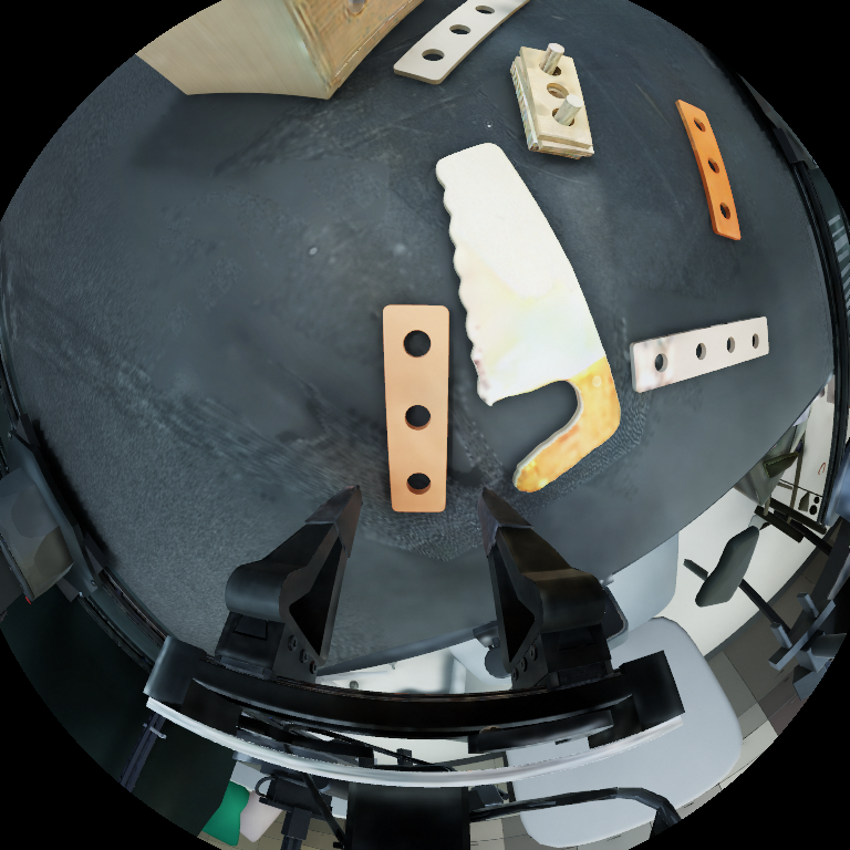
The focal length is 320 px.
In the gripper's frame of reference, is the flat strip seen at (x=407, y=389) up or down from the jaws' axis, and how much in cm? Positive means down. -4.4
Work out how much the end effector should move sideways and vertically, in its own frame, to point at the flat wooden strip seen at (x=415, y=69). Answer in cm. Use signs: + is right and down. [-0.2, -22.6]
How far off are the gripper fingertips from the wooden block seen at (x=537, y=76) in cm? 22.9
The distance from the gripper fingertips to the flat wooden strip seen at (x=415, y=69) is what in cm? 23.5
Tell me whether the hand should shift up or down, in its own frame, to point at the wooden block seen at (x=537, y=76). up
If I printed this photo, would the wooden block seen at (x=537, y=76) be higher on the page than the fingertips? yes
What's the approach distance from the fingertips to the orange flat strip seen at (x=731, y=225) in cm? 5.1
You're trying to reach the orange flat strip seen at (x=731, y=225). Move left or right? right
